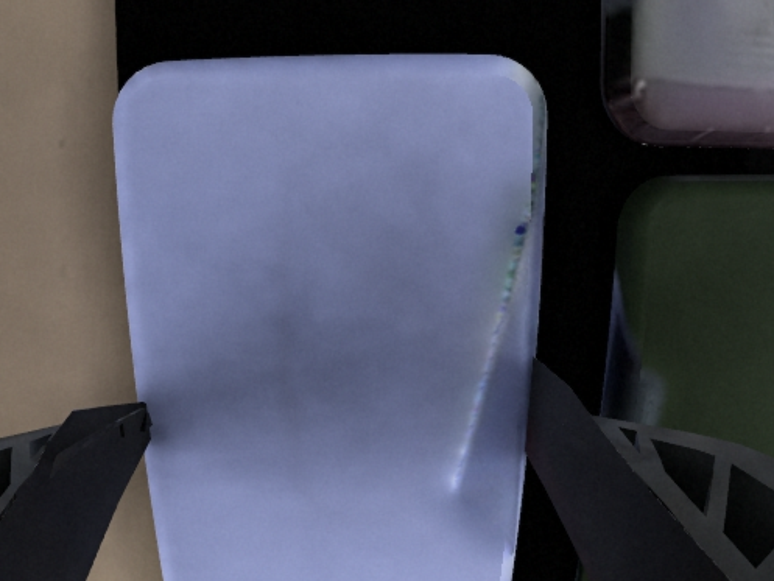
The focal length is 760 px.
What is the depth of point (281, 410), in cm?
11.9
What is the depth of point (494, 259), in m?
0.114
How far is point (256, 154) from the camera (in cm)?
11.0
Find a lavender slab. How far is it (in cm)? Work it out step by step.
Position in the image: (295, 360)
Endpoints: (134, 363), (535, 352)
Apparent size = √((535 − 134)² + (363 − 352)²) = 401 px
True size ≈ 6.4 cm
Depth = focal length × true size / apparent size = 760 × 6.4 / 401 = 12.1 cm
